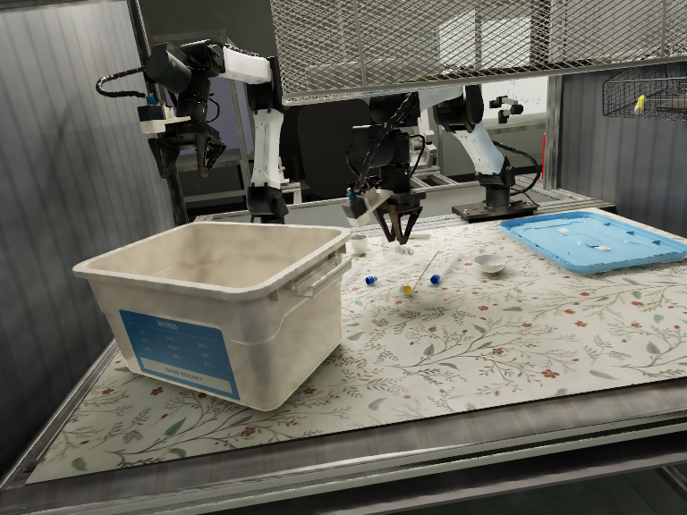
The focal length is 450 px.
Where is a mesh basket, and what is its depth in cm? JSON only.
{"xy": [402, 86], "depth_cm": 37.3}
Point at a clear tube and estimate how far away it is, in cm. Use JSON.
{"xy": [386, 274], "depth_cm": 88.4}
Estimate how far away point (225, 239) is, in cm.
74.8
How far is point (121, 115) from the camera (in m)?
1.030
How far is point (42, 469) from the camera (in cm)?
48.9
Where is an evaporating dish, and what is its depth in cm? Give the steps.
Pixel: (487, 260)
Endpoints: (474, 263), (507, 263)
Size in pixels = 507 - 474 = 33 px
True size ≈ 6.1 cm
Depth = focal length * true size / size in pixels = 450 * 6.1 / 33 = 83.2 cm
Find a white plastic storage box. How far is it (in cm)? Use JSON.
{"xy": [279, 293], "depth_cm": 50.0}
